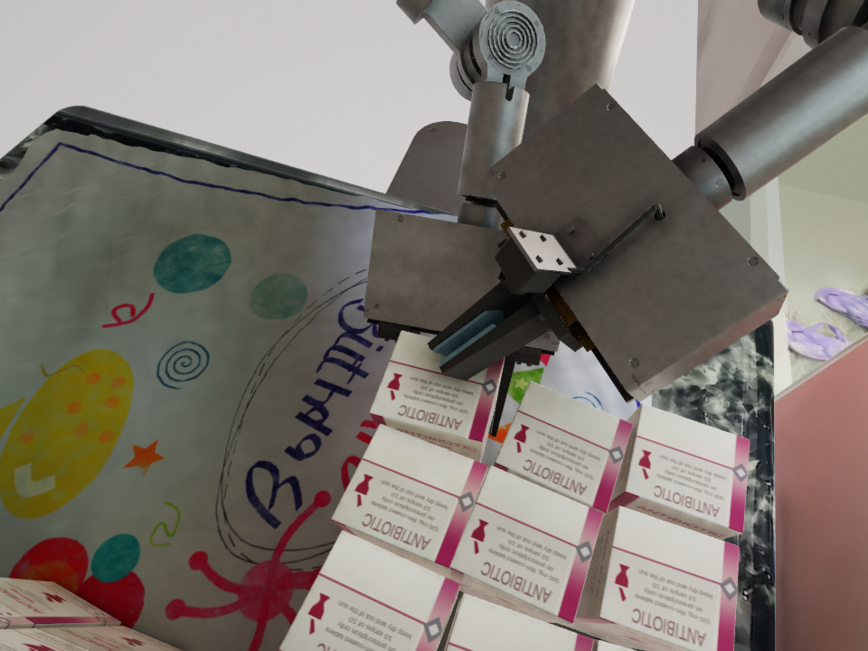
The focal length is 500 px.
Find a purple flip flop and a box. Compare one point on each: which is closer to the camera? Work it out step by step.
Purple flip flop: pixel (842, 306), depth ≈ 132.5 cm
Box: pixel (541, 542), depth ≈ 26.8 cm
Comparison: 26.8 < 132.5
Closer: box
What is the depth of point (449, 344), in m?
0.286
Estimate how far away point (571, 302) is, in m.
0.251
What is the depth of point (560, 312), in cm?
25.7
